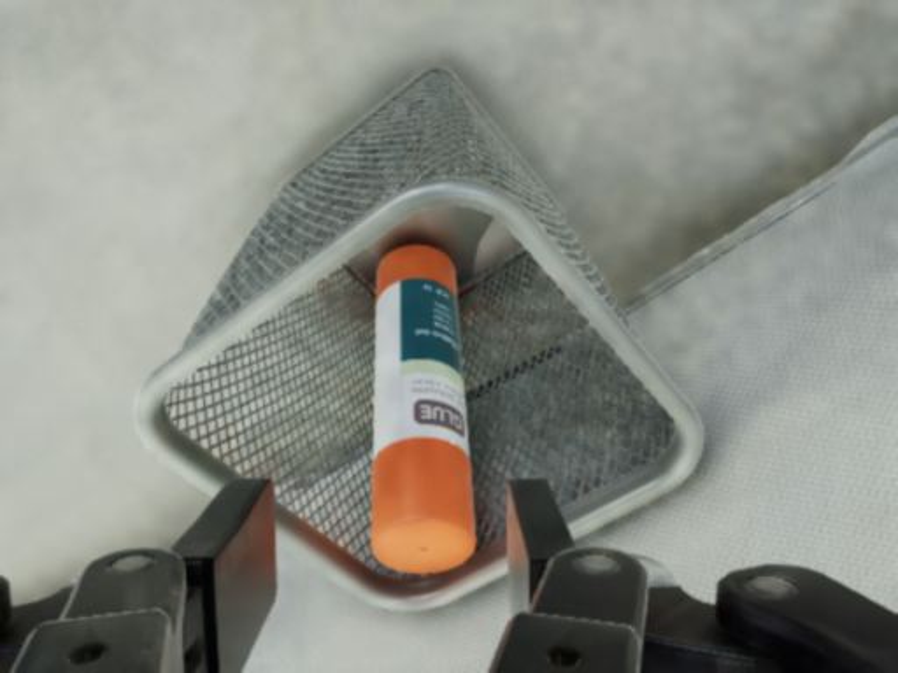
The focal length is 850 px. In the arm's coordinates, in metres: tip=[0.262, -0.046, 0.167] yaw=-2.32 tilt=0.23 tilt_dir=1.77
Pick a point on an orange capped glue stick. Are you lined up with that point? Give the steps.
Orange capped glue stick: pixel (420, 286)
Going straight down, the gripper lands at: (478, 304)
Offset right in the image ~ -0.017 m
Offset up in the image ~ 0.011 m
Image right, in the arm's axes = (cos(yaw), sin(yaw)) = (cos(-2.32), sin(-2.32)) = (-0.681, -0.732)
Image up, in the arm's axes = (-sin(yaw), cos(yaw)) = (0.732, -0.681)
Move = offset right * image right + offset up * image up = -0.017 * (-0.681, -0.732) + 0.011 * (0.732, -0.681) = (0.020, 0.005) m
New position = tip + move = (0.262, -0.046) + (0.020, 0.005) = (0.282, -0.041) m
Distance to move = sqrt(0.020**2 + 0.005**2) = 0.021 m
Lined up (within 0.02 m)? 0.021 >= 0.02, so no
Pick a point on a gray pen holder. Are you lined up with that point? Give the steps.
Gray pen holder: pixel (384, 204)
Going straight down, the gripper lands at: (478, 304)
Offset right in the image ~ -0.005 m
Offset up in the image ~ 0.053 m
Image right, in the arm's axes = (cos(yaw), sin(yaw)) = (cos(-2.32), sin(-2.32)) = (-0.681, -0.732)
Image up, in the arm's axes = (-sin(yaw), cos(yaw)) = (0.732, -0.681)
Move = offset right * image right + offset up * image up = -0.005 * (-0.681, -0.732) + 0.053 * (0.732, -0.681) = (0.042, -0.032) m
New position = tip + move = (0.262, -0.046) + (0.042, -0.032) = (0.304, -0.078) m
Distance to move = sqrt(0.042**2 + (-0.032)**2) = 0.053 m
Lined up (within 0.02 m)? 0.053 >= 0.02, so no
